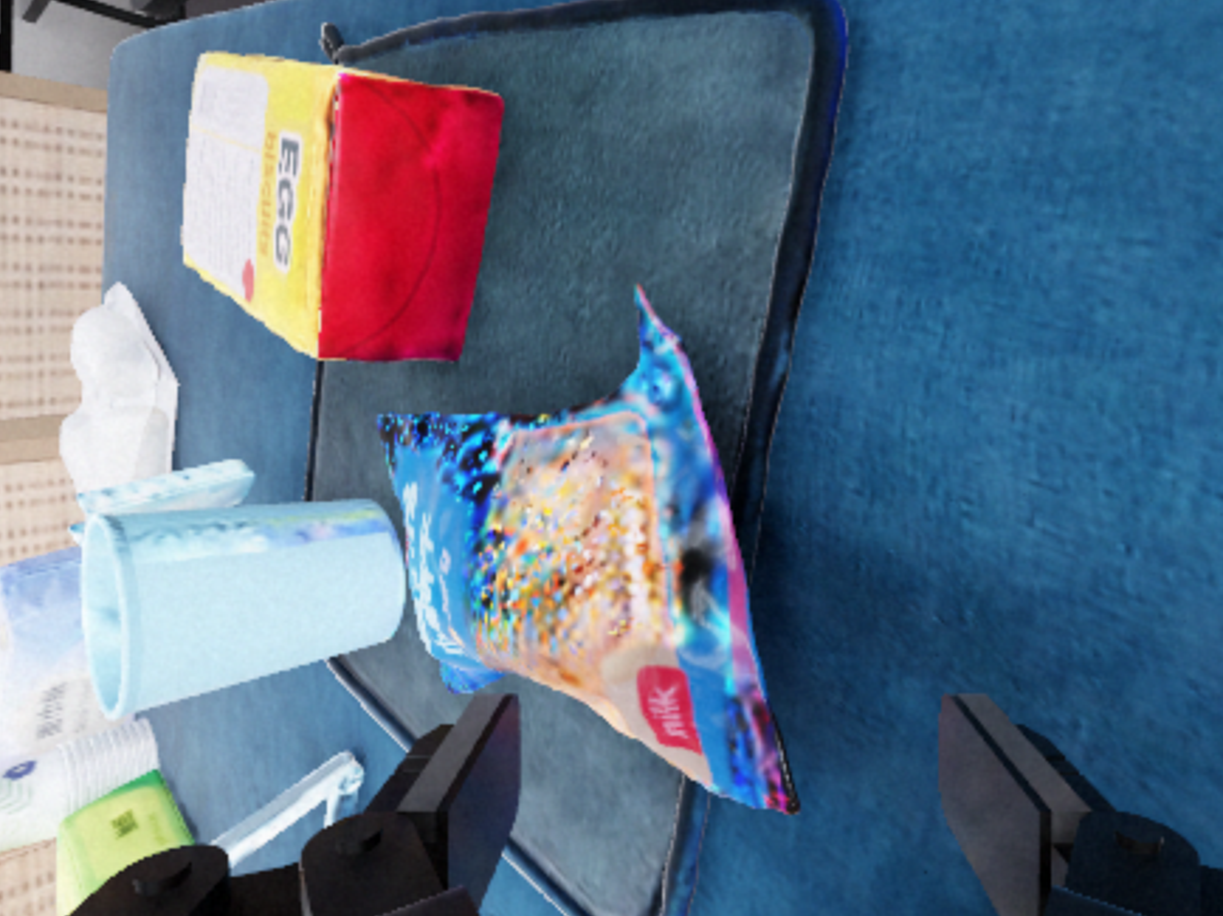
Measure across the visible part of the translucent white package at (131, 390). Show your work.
Physical span ≈ 7.5 cm
Endpoints: (84, 386), (176, 394)
Span in the image = sqrt((176 - 84)^2 + (394 - 386)^2) = 92 px
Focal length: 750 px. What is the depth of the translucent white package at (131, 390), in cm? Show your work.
Depth = focal length * physical span / span in the image = 750 * 7.5 / 92 = 61.1 cm
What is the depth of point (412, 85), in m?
0.25
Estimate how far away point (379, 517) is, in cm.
33.3
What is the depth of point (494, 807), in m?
0.12
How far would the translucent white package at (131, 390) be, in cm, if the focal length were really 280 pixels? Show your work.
Depth = focal length * physical span / span in the image = 280 * 7.5 / 92 = 22.8 cm
